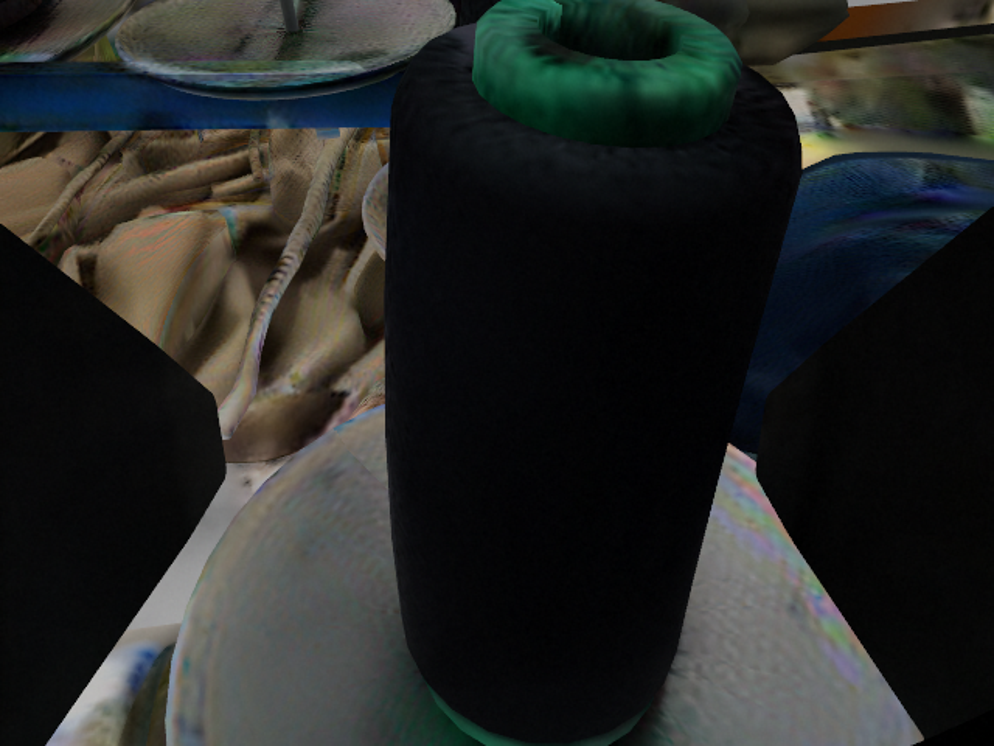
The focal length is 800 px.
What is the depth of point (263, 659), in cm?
13.9
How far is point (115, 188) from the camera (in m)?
0.634
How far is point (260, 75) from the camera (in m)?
0.272
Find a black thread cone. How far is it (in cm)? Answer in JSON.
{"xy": [553, 289], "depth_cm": 6.7}
